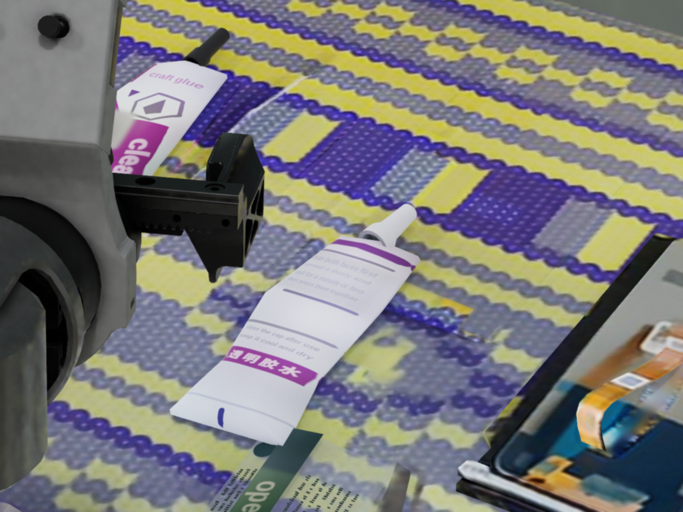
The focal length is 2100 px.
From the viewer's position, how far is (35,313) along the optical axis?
0.51 m

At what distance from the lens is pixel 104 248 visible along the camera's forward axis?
571mm

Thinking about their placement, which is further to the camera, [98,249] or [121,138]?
[121,138]

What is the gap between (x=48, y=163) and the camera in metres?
0.56

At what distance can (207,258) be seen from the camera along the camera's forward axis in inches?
24.04

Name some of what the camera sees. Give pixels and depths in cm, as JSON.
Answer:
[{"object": "white glue tube", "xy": [290, 329], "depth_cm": 84.9}]

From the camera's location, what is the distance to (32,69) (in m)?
0.56

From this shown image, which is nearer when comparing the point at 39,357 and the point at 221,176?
the point at 39,357

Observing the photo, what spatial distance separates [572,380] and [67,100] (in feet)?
1.10

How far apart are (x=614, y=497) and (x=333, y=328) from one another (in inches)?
5.49

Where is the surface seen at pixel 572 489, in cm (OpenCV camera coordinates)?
(8.6, 8.7, 78.6)

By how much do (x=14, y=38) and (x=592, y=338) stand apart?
1.185ft

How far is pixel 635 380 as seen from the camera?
816 millimetres

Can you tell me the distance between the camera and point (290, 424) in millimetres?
818

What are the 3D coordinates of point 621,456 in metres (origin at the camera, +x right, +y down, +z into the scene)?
(0.107, 0.076, 0.800)

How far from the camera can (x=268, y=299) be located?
864 millimetres

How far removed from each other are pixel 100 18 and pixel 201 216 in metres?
0.07

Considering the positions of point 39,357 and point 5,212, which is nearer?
point 39,357
